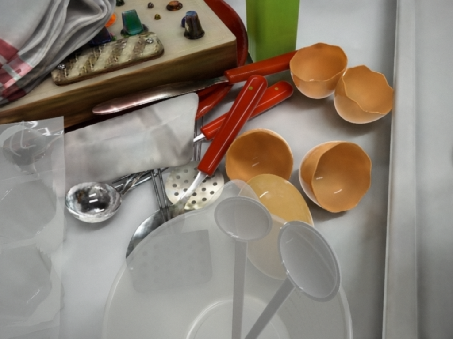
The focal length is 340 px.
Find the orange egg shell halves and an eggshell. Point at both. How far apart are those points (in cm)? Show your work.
Orange egg shell halves: at (365, 88), depth ≈ 27.6 cm
Eggshell: at (320, 60), depth ≈ 29.3 cm
Gap in the image plane ≈ 4.1 cm
Depth gap = 29.3 − 27.6 = 1.7 cm
Straight-line distance = √(gap in the image plane² + depth gap²) = √(4.1² + 1.7²) = 4.4 cm
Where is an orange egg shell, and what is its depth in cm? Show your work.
Location: (334, 182)
Edge pixels: (335, 140), (335, 212)
Apparent size = 212 − 140 = 72 px
Physical size ≈ 4.6 cm
Distance = focal length × physical size / apparent size = 340 × 4.6 / 72 = 21.7 cm
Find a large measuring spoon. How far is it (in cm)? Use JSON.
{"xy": [317, 264], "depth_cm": 12.3}
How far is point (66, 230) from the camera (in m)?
0.23
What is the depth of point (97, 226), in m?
0.23
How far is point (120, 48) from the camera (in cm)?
26.2
